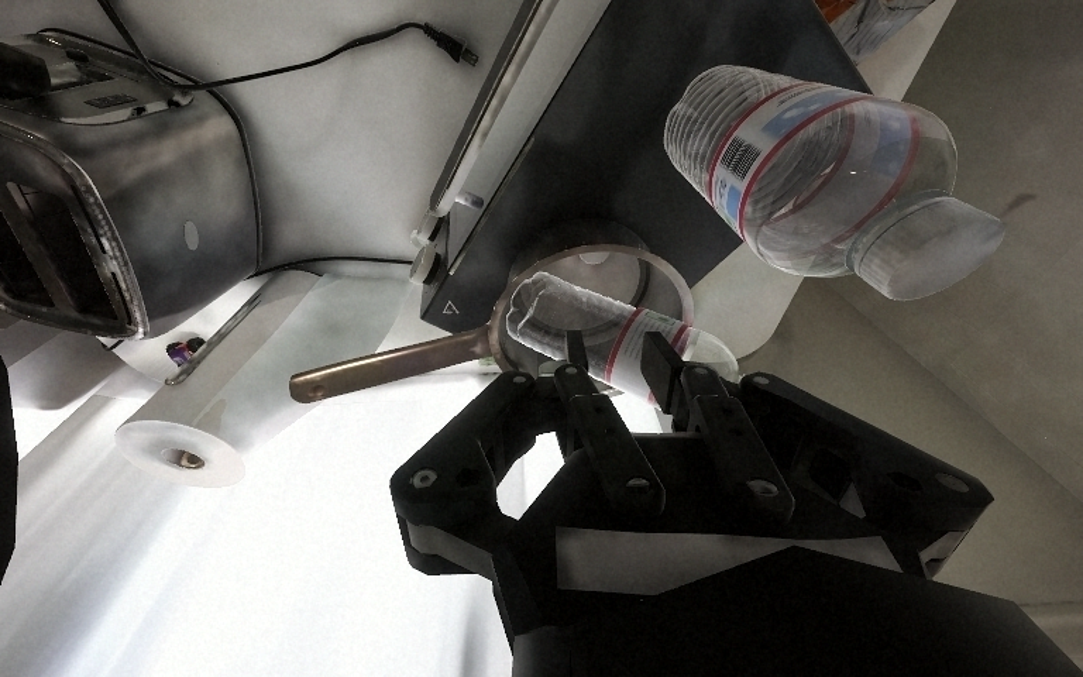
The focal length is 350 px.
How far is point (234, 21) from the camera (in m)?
0.350
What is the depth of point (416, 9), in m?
0.350
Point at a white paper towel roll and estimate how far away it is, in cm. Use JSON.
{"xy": [233, 430], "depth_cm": 35.6}
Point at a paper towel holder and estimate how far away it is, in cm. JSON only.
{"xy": [168, 382], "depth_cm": 34.9}
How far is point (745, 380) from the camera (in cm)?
12.0
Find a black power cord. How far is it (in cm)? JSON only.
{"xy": [451, 41], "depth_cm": 34.9}
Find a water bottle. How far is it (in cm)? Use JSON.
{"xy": [770, 141], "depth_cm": 13.9}
